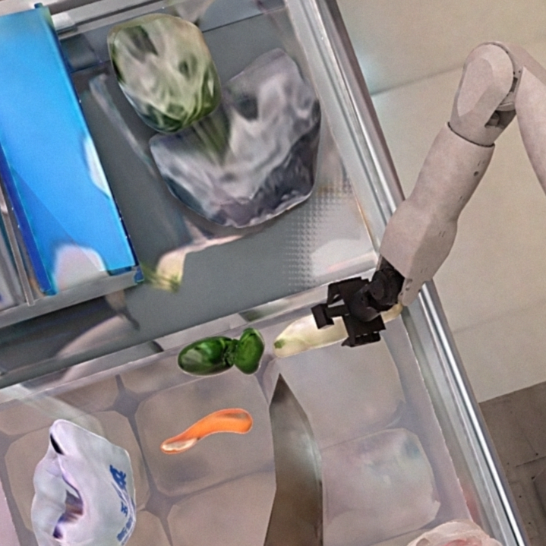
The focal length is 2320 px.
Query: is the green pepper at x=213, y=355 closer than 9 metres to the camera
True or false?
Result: True
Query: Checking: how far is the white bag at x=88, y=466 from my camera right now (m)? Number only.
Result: 4.22
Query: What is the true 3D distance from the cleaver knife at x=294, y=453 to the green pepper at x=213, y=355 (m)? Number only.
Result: 0.25
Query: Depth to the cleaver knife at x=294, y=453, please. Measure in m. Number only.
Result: 4.39
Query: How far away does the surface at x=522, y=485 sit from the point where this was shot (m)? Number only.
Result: 5.00
